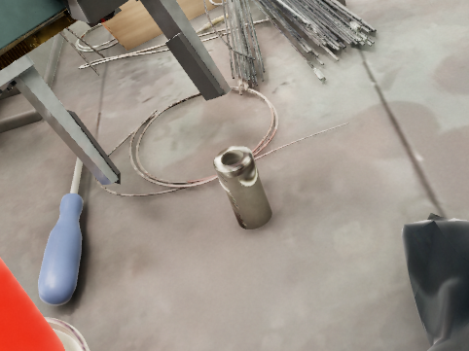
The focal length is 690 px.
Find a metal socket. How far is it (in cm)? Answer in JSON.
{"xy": [232, 177], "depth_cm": 36.4}
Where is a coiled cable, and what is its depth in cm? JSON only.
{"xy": [152, 117], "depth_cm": 51.1}
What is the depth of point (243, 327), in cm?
33.4
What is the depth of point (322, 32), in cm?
51.3
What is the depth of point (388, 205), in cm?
37.1
